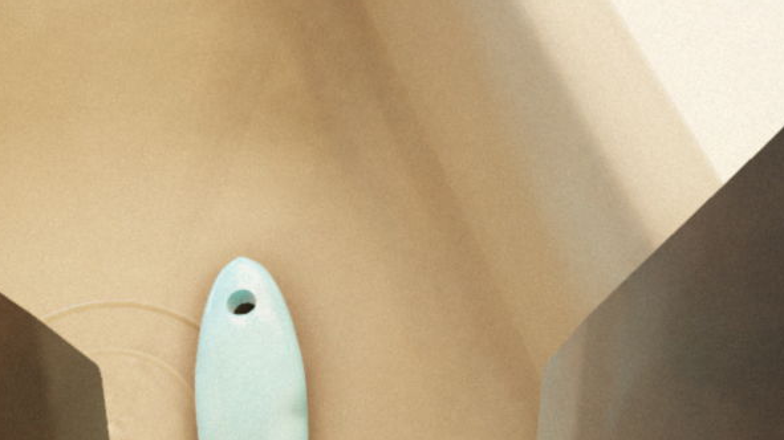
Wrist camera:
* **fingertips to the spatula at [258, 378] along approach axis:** 7 cm
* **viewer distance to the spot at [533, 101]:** 13 cm
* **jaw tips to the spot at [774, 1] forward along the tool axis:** 6 cm
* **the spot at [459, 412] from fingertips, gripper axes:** right by 2 cm; down by 5 cm; forward by 7 cm
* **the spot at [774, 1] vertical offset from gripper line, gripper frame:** up by 3 cm
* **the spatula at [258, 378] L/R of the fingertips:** left
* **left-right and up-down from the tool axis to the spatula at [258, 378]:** left by 2 cm; down by 4 cm
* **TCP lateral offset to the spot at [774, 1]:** right by 6 cm
